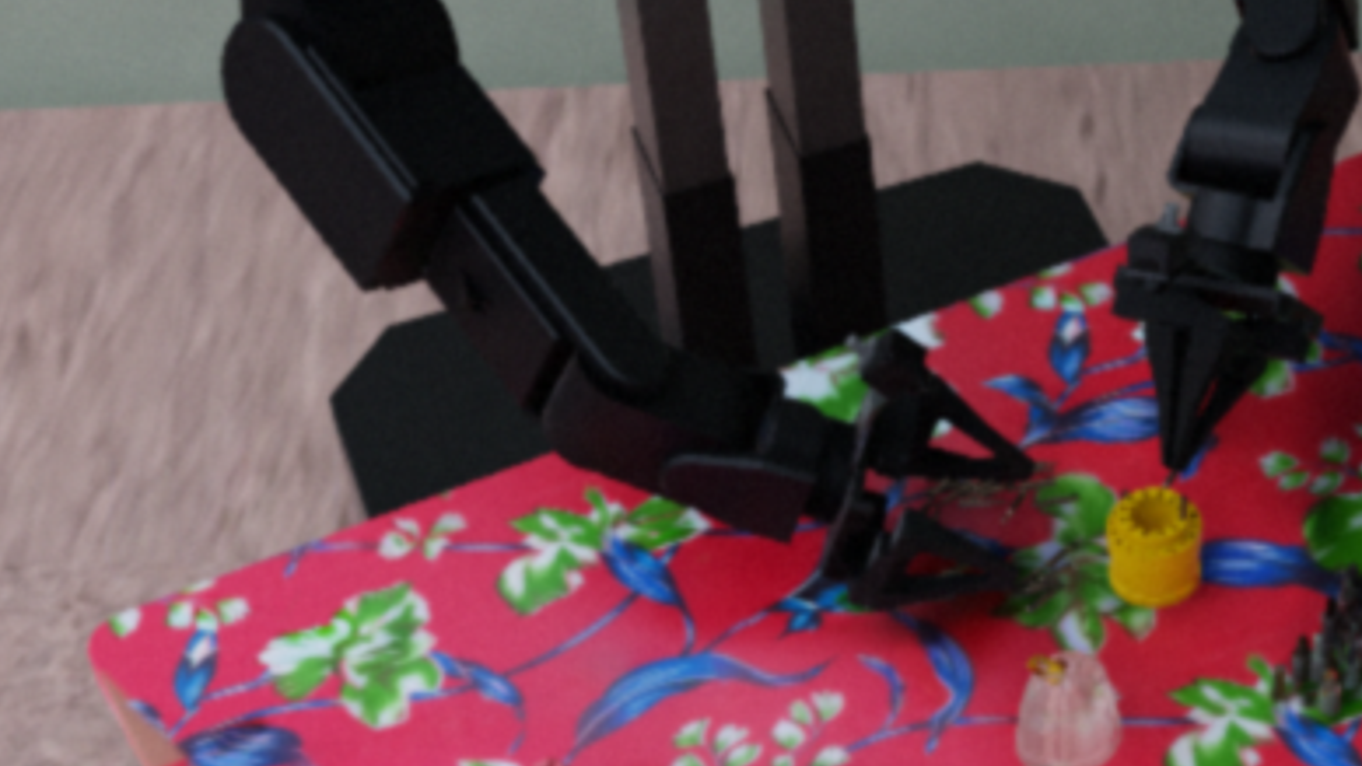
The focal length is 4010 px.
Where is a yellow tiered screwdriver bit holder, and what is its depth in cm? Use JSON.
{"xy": [1136, 550], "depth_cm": 215.8}
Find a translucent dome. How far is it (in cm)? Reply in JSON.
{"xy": [1073, 718], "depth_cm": 209.2}
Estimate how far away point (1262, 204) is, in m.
2.17
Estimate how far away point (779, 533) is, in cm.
218.4
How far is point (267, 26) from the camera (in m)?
2.22
